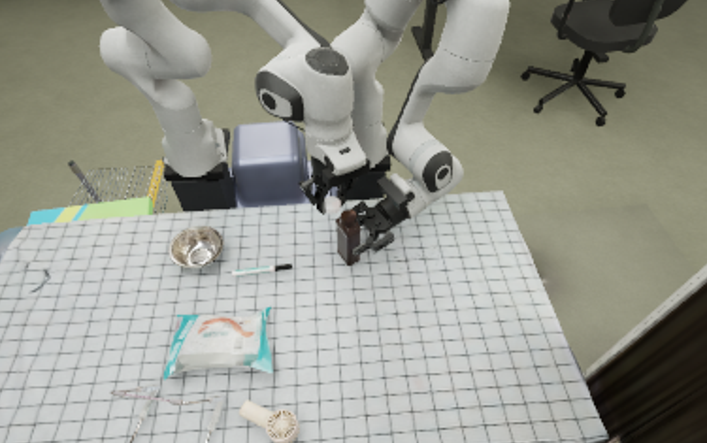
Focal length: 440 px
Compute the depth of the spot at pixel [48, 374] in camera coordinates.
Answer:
911 mm
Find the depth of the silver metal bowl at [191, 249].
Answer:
1132 mm
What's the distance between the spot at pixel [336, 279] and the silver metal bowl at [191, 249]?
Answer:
391 mm
